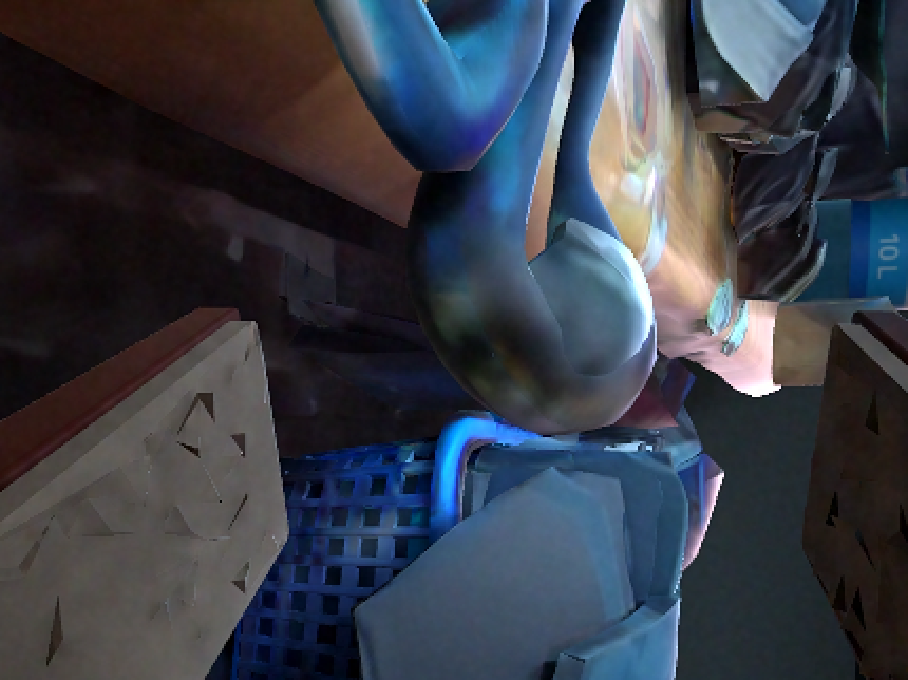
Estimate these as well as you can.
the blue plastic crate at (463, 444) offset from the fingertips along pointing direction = 345 millimetres
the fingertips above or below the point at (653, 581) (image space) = above
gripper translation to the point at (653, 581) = right by 55 millimetres, then down by 242 millimetres, then forward by 315 millimetres
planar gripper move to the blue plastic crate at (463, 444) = left by 57 millimetres, then down by 170 millimetres
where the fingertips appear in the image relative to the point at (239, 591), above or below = above
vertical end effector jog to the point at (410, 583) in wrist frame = down by 197 millimetres
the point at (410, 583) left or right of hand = left
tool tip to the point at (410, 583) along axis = 247 millimetres
